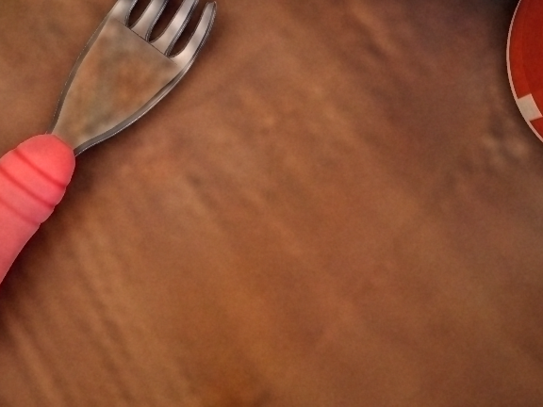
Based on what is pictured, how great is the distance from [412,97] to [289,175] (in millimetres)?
38

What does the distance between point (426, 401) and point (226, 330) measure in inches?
2.21

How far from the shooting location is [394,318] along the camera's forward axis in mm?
165

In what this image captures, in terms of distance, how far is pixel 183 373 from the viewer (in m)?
0.165

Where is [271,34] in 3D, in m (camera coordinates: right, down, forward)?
(0.000, -0.045, 0.165)

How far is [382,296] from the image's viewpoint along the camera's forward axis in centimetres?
16.5

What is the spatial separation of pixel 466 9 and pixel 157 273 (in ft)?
0.353

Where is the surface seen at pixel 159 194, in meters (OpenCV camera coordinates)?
(-0.030, -0.002, 0.165)

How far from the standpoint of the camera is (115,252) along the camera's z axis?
0.543 ft

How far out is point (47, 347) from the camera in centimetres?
16.5

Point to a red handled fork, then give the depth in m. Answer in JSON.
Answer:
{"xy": [91, 108], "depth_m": 0.160}

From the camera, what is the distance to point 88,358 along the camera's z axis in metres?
0.165

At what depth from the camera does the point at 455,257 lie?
6.49 inches

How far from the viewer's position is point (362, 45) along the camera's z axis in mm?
165

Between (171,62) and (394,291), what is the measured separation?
0.084 metres
